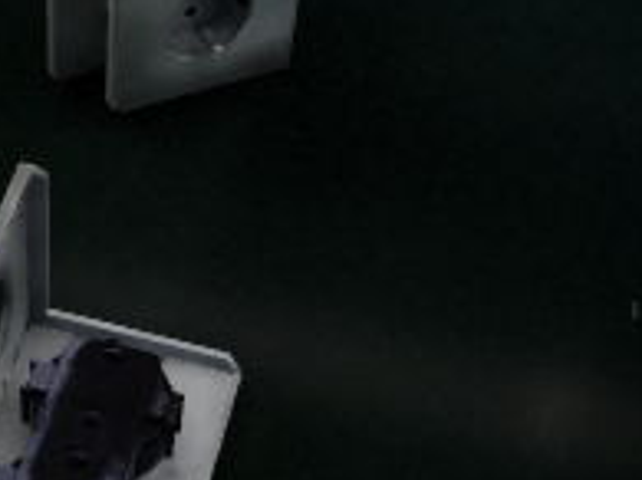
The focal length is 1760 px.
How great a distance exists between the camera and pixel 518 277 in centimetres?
71.4

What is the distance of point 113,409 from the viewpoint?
0.613m

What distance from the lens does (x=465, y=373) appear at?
679 mm

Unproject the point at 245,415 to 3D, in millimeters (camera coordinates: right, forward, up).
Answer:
(-28, 653, -65)

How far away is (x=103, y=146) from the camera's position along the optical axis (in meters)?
0.739

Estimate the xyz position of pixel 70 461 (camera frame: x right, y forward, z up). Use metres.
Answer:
(-0.085, 0.593, -0.076)

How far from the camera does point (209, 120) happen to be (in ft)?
2.480

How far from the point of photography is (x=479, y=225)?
731 mm

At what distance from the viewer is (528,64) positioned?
2.624ft

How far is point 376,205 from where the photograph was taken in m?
0.733

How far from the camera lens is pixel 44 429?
0.604m

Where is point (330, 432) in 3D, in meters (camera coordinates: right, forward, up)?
(0.004, 0.653, -0.071)
